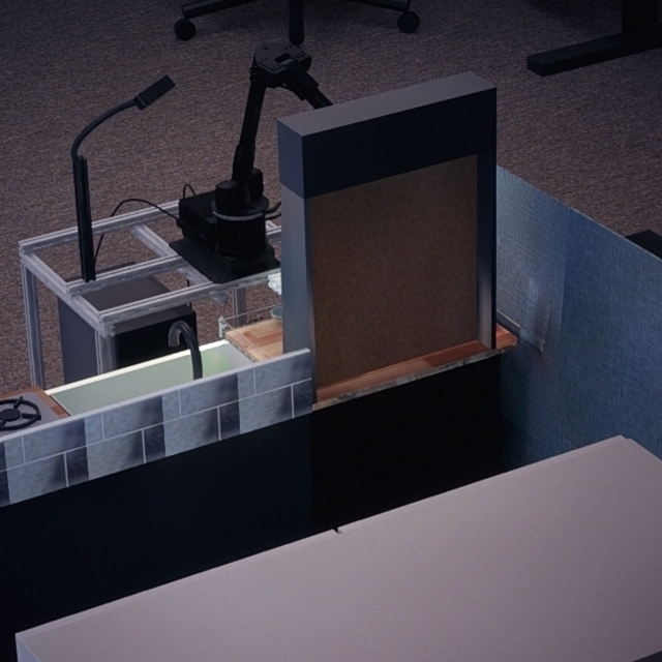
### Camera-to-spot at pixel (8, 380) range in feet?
Looking through the camera, the spot at pixel (8, 380) is about 17.2 feet away.

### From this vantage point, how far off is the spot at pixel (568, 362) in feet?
From the viewpoint of this photo, the spot at pixel (568, 362) is 13.7 feet away.

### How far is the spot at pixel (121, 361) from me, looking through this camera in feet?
The estimated depth of the spot at pixel (121, 361) from the camera is 14.7 feet.

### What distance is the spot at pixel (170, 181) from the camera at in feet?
Seen from the camera, the spot at pixel (170, 181) lies at a depth of 19.9 feet.

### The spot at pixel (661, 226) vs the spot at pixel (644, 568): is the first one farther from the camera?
Yes

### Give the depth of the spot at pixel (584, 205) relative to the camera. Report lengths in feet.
Looking through the camera, the spot at pixel (584, 205) is about 19.3 feet away.

